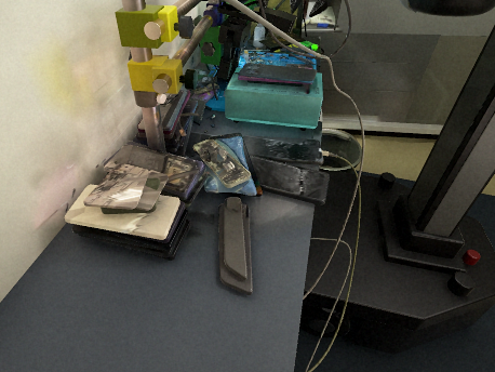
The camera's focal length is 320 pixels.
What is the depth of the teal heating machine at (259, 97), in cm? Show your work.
Real size: about 20.9 cm
Edges: (224, 95), (323, 102)
Apparent size = sqrt((323 - 224)^2 + (102 - 95)^2) = 99 px
Depth = focal length * real size / apparent size = 320 * 20.9 / 99 = 67.6 cm
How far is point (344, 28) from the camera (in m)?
1.625
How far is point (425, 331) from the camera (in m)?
0.966
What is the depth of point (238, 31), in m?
0.722
